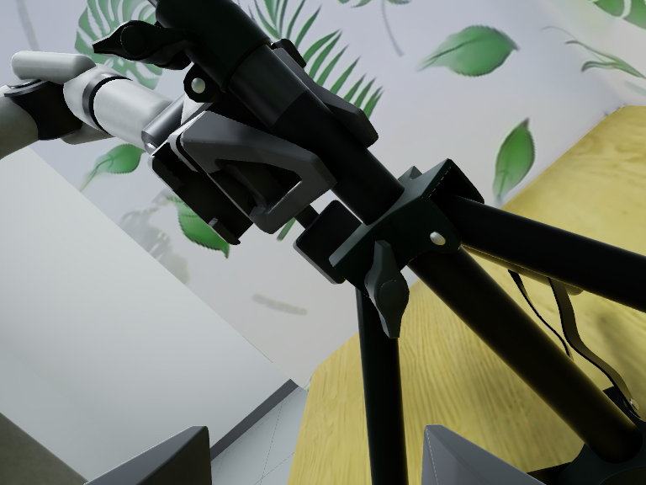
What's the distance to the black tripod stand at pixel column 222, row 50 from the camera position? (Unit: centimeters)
~15.6 cm
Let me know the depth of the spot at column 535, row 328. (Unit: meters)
~0.183 m
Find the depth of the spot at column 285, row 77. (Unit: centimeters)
~16.2 cm
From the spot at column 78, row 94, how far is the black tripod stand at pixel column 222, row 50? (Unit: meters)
~0.387 m
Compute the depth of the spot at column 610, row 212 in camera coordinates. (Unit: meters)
~0.424 m
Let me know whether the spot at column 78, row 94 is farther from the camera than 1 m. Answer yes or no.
no
